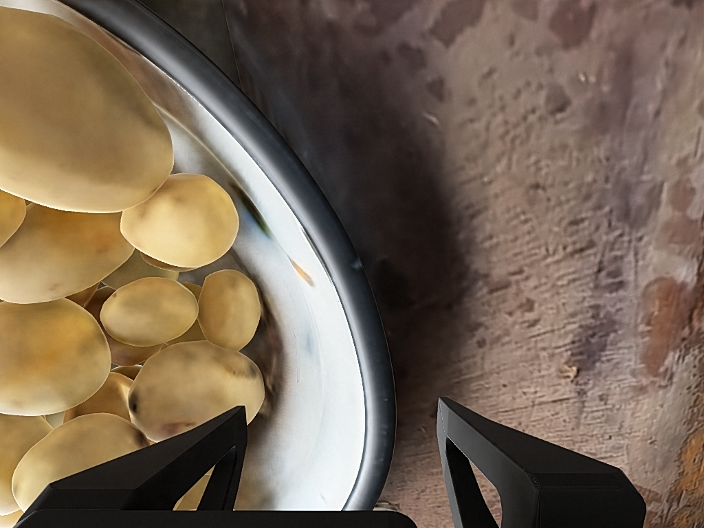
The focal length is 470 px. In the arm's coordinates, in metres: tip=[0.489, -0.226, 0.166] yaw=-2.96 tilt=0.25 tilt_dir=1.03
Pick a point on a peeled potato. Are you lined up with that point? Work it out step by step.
Peeled potato: pixel (188, 211)
Where the gripper would land: (369, 307)
Offset right in the picture ≈ -0.087 m
Offset up in the picture ≈ 0.043 m
Picture right, in the arm's axes = (cos(yaw), sin(yaw)) = (cos(-2.96), sin(-2.96)) = (-0.984, -0.181)
Picture up, in the arm's axes = (-sin(yaw), cos(yaw)) = (0.181, -0.984)
Move = offset right * picture right + offset up * picture up = -0.087 * (-0.984, -0.181) + 0.043 * (0.181, -0.984) = (0.093, -0.027) m
Goal = tip + move = (0.489, -0.226) + (0.093, -0.027) = (0.582, -0.253) m
Length of the move = sqrt(0.093^2 + (-0.027)^2) = 0.097 m
Lined up (within 0.02 m)? 0.097 >= 0.02, so no
